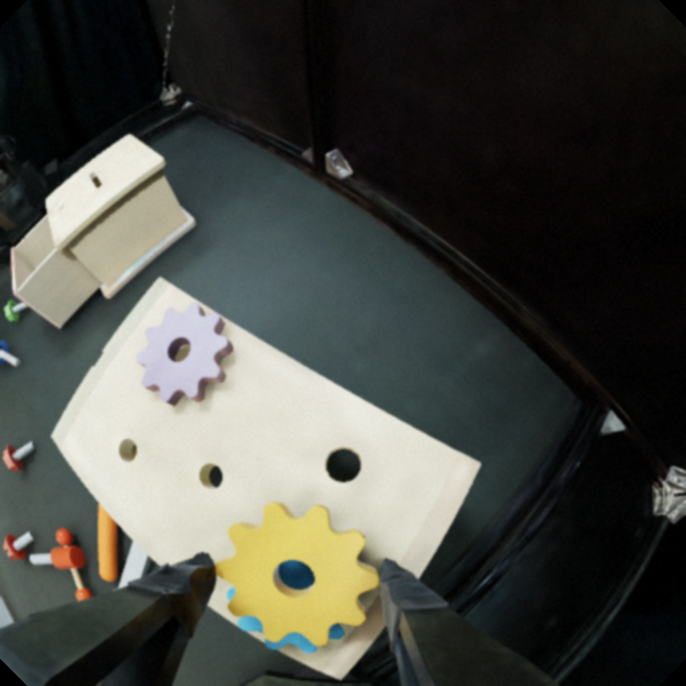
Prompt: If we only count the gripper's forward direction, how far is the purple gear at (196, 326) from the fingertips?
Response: Along where the gripper points, the separation between its tips and the purple gear at (196, 326) is 76 mm.

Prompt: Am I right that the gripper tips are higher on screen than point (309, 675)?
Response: Yes.

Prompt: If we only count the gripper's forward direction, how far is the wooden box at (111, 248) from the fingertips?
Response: Along where the gripper points, the separation between its tips and the wooden box at (111, 248) is 230 mm.

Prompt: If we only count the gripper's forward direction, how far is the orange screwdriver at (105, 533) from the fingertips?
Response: Along where the gripper points, the separation between its tips and the orange screwdriver at (105, 533) is 93 mm.

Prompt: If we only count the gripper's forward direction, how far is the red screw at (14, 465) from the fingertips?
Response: Along where the gripper points, the separation between its tips and the red screw at (14, 465) is 109 mm.

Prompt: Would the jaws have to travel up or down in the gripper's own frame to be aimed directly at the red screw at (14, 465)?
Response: In the end effector's frame, the vertical direction toward the red screw at (14, 465) is down.

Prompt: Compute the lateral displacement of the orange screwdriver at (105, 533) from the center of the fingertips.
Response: Centering the tool tip on the orange screwdriver at (105, 533) calls for a sideways translation of 203 mm left.

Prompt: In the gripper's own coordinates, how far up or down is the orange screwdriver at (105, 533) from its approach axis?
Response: The up/down move of the end effector in its own frame that lines it up with the orange screwdriver at (105, 533) is 119 mm down.

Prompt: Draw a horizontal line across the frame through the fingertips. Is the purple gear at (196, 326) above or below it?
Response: The purple gear at (196, 326) appears above the fingertips in the frame.

